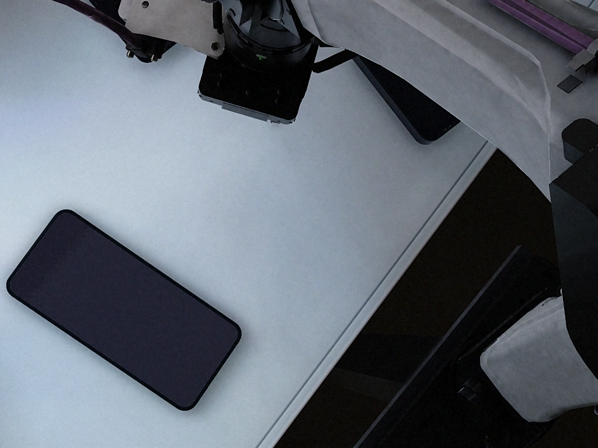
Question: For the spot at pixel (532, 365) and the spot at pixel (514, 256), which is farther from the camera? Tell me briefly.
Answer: The spot at pixel (514, 256) is the farther one.

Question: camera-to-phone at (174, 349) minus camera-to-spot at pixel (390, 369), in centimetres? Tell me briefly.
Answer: Looks like -23.2 cm.

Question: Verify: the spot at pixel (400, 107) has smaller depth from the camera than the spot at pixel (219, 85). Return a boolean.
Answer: false

